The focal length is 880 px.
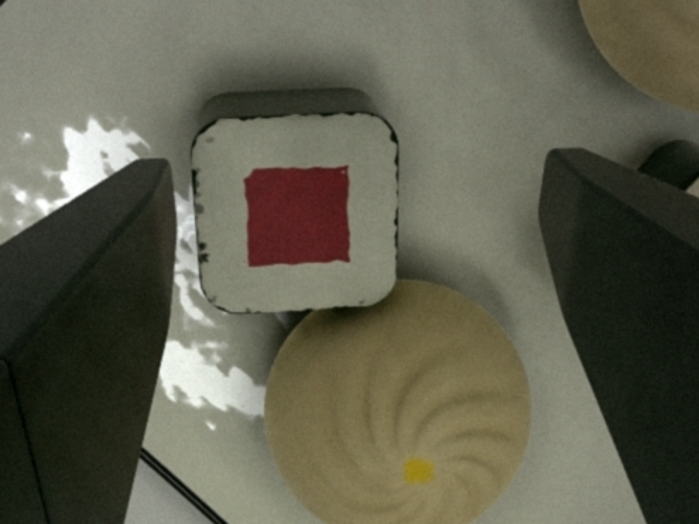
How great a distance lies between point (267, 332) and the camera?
214 mm

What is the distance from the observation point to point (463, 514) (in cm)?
19.1

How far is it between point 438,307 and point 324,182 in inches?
1.52

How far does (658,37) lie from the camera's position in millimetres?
158

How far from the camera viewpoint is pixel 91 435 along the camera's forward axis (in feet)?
0.252

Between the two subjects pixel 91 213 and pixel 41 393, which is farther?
pixel 91 213

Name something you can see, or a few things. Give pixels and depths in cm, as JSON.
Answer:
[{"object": "sushi", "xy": [305, 240], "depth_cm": 17.9}]

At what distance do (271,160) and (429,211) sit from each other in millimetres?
50

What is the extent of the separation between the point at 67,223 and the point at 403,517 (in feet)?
0.405

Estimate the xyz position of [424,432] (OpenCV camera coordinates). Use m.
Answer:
(0.015, 0.034, 0.178)

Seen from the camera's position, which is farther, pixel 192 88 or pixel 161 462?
pixel 161 462

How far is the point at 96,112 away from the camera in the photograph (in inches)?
7.33

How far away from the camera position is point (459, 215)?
207 millimetres

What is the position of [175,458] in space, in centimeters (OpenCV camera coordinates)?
(-4.3, 4.9, 21.7)

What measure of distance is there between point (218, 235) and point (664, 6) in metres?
0.093

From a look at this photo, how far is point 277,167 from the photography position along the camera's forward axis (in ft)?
0.564

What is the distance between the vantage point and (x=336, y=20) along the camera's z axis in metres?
0.187

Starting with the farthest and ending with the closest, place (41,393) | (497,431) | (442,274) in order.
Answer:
(442,274) → (497,431) → (41,393)
